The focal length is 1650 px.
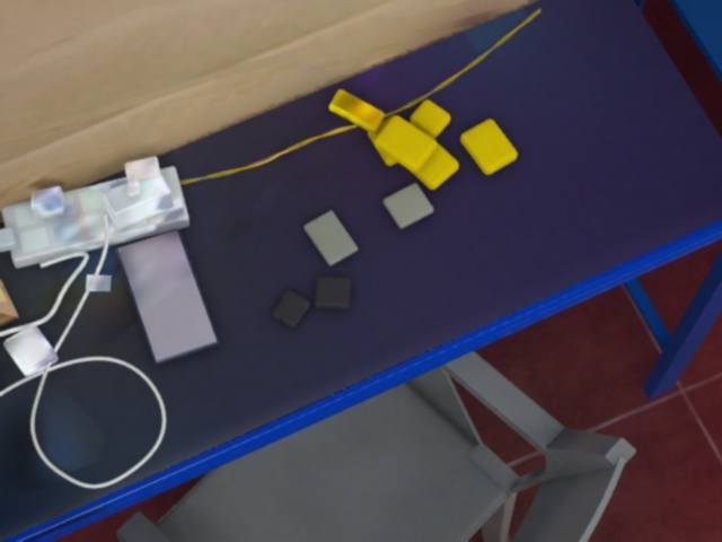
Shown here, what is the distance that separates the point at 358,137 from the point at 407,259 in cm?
18.7

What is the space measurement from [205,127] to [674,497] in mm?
1132

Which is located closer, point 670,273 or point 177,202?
point 177,202

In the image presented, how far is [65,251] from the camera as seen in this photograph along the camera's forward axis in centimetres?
207.9

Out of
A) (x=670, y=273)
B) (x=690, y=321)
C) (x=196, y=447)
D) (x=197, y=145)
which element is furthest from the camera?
(x=670, y=273)

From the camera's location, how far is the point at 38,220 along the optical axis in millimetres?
2086

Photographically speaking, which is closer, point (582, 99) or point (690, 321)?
point (582, 99)

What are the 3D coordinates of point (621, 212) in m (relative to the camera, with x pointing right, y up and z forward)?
(0.339, 0.076, 2.152)

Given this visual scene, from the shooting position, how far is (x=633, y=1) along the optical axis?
2283 mm

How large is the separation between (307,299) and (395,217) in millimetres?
159

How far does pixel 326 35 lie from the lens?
2110 millimetres

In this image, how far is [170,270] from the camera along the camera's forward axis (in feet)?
6.84

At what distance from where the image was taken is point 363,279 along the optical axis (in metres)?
2.10

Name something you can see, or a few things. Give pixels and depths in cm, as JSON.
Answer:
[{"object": "power strip", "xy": [51, 218], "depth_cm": 208.8}, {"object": "charger", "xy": [26, 356], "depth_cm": 202.0}, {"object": "pale lavender slab", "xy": [178, 329], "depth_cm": 205.3}]

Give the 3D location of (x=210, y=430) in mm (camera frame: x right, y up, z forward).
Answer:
(-184, -195, 2012)

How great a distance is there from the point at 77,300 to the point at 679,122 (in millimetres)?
830

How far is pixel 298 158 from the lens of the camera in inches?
85.26

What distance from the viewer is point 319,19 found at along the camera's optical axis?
2067 millimetres
